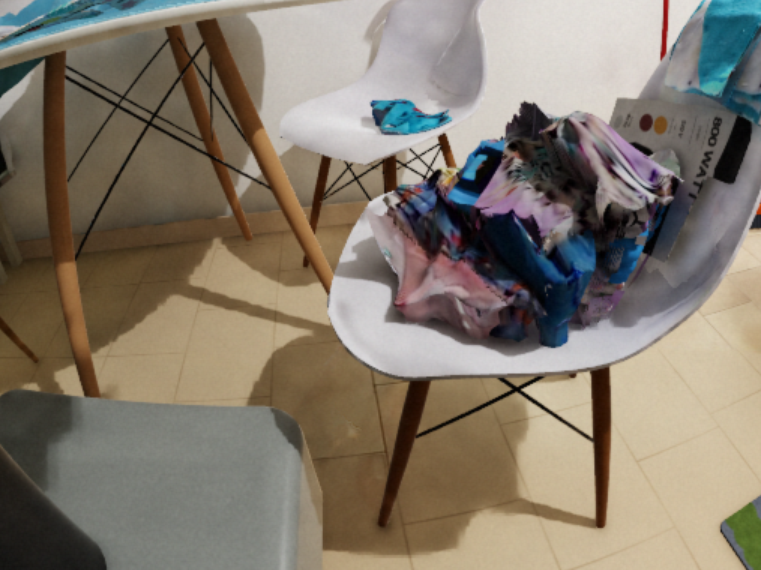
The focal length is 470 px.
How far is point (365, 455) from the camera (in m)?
0.804
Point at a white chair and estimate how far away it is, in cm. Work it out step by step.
Pixel: (425, 45)
Endpoints: (295, 144), (487, 53)
Apparent span = √((487 - 295)² + (144 - 53)²) = 212 px
Real span ≈ 52.1 cm
Depth = focal length × real span / apparent span = 470 × 52.1 / 212 = 115.5 cm
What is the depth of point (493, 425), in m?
0.860
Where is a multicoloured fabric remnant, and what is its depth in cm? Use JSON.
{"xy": [547, 158], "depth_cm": 49.7}
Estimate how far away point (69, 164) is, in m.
1.303
